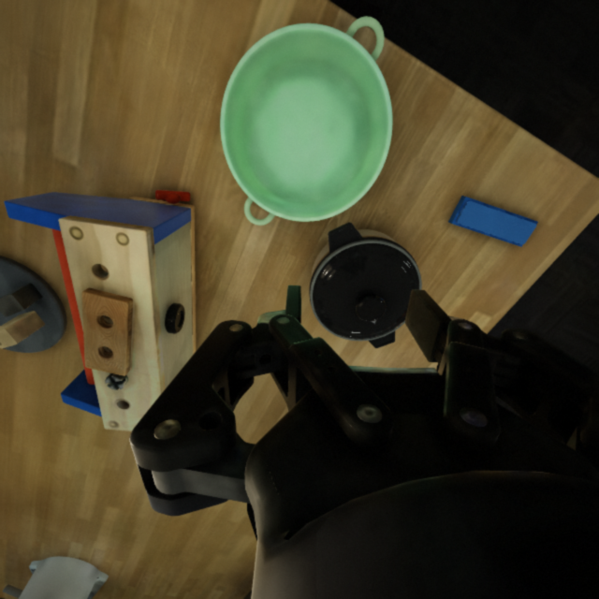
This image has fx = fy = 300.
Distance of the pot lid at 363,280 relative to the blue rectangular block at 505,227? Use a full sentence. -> Going straight from the blue rectangular block at 505,227 to the pot lid at 363,280 covers 18.6 cm.
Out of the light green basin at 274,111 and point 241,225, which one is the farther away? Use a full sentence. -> Comparing point 241,225 and the light green basin at 274,111, the more distant object is point 241,225.
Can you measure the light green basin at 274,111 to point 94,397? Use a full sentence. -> The vector from the light green basin at 274,111 to point 94,397 has a length of 39.5 cm.
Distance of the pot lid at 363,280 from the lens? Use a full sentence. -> From the lens, the pot lid at 363,280 is about 31.4 cm away.
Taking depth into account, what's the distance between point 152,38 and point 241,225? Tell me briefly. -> The distance of point 152,38 from point 241,225 is about 18.8 cm.
